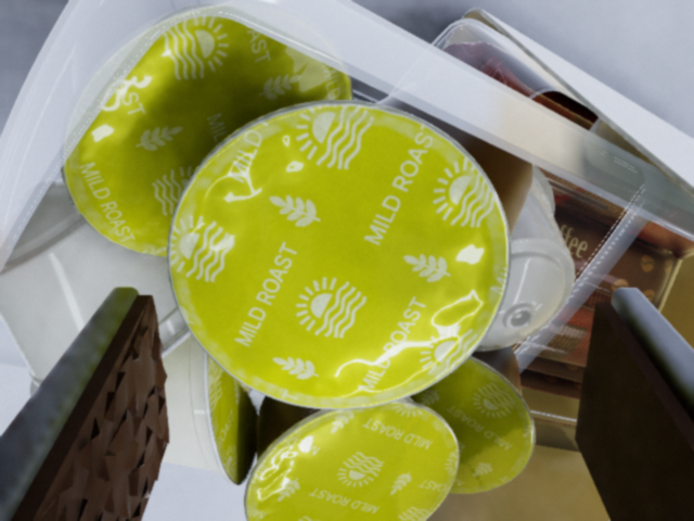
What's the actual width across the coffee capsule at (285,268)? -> 5.3 cm
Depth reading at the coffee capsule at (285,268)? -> 11.3 cm
